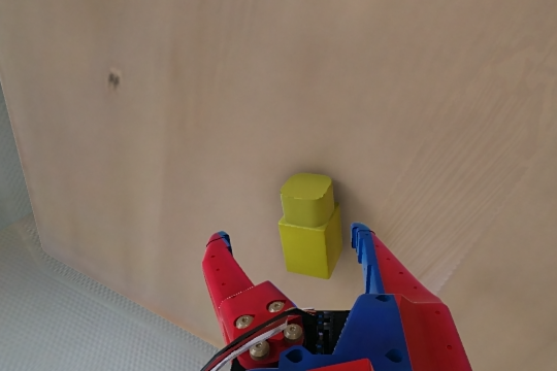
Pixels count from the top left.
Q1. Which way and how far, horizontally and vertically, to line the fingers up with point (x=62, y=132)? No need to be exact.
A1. 21 cm to the left; 0 cm up

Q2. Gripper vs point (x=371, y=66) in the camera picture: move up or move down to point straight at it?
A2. Up

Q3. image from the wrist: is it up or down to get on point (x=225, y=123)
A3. Up

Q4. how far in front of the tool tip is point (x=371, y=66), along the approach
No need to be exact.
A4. 4 cm

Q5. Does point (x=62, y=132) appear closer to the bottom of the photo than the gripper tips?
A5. No

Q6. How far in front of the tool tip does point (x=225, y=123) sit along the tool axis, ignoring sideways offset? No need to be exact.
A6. 8 cm

